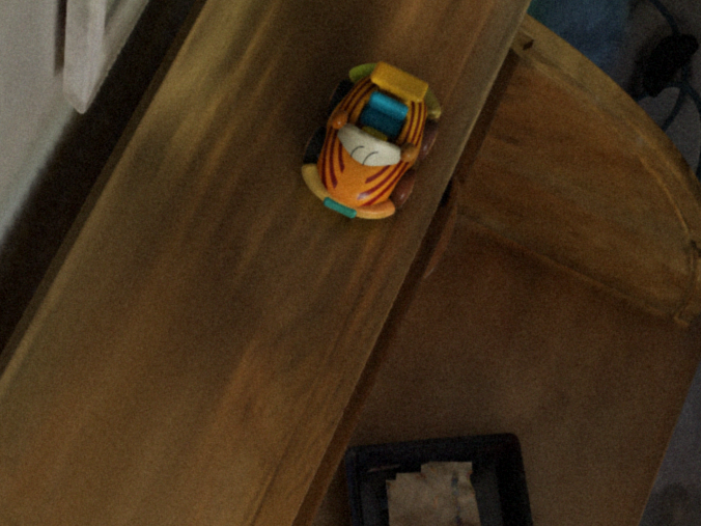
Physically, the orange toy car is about 0.12 m in length.
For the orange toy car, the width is 0.07 m.
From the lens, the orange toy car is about 1.30 m away.
